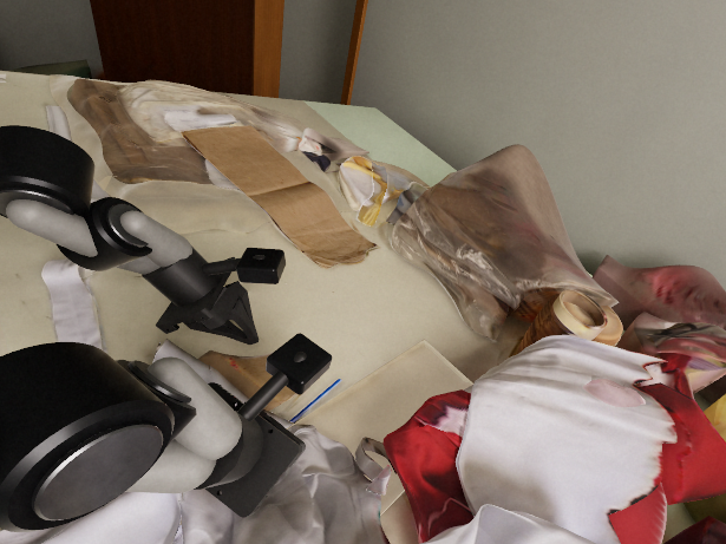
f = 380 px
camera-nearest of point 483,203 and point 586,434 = point 586,434
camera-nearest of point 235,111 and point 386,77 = point 235,111
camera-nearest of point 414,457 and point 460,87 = point 414,457
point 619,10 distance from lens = 0.81 meters
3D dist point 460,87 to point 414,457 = 1.22 meters
